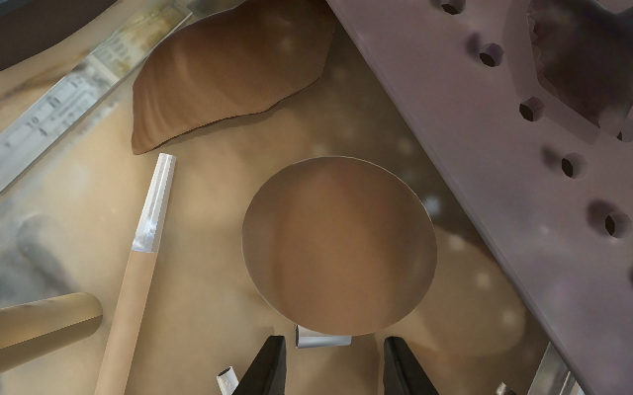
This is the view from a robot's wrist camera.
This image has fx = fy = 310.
From the end effector fingertips to the spot at pixel (494, 142) it is 7.3 cm.
To be level with the wooden stick at (158, 196), the gripper must still advance 3.0 cm.
In the eye-in-hand camera, the up/down gap between the gripper's aim and the wooden stick at (158, 196) is 3.6 cm up.
You point straight at the spot at pixel (490, 27) after moving 3.5 cm to the right and 8.8 cm up.
From the end effector fingertips to the spot at pixel (49, 100) it is 14.0 cm.
